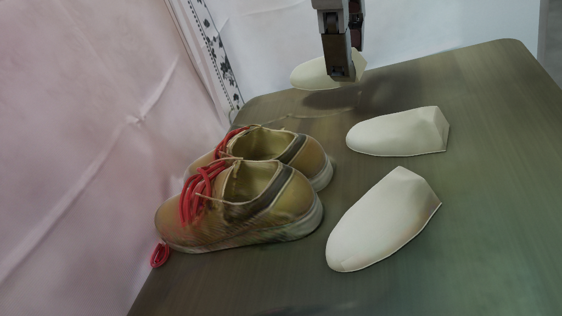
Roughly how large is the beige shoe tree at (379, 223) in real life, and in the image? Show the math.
Actual size ≈ 14.6 cm
Endpoints: (329, 266), (427, 183)
Apparent size = √((427 - 329)² + (266 - 183)²) = 128 px
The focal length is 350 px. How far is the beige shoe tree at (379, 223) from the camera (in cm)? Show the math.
Distance = focal length × actual size / apparent size = 350 × 14.6 / 128 = 39.9 cm
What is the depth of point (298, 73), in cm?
65.4
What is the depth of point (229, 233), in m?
0.466
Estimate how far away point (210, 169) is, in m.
0.462
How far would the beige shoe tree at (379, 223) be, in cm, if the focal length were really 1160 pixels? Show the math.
Distance = focal length × actual size / apparent size = 1160 × 14.6 / 128 = 132.3 cm
